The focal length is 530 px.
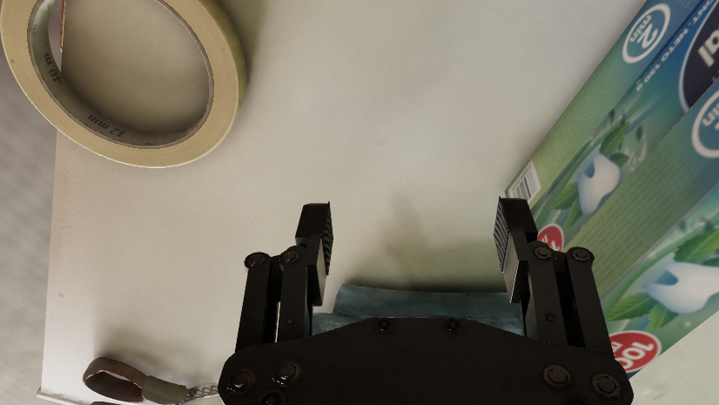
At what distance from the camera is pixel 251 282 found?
14.7cm

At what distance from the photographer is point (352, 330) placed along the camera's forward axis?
12.8 cm

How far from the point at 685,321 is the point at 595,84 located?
0.347 feet

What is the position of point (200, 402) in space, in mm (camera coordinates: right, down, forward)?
(-120, 152, 405)

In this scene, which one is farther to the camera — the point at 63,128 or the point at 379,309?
the point at 379,309

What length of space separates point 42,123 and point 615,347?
1.518 meters

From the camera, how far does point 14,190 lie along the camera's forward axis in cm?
152.8

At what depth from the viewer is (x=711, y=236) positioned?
15.8cm

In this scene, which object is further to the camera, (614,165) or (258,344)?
(614,165)

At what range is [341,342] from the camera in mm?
125

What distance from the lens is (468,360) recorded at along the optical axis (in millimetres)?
119

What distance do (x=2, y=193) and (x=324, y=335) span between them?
174.0 cm

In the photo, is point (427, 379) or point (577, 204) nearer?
point (427, 379)

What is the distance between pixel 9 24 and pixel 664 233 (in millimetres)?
267

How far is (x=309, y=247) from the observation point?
157mm

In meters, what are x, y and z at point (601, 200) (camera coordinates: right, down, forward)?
(0.093, 0.000, 0.201)

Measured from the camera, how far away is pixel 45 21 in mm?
239
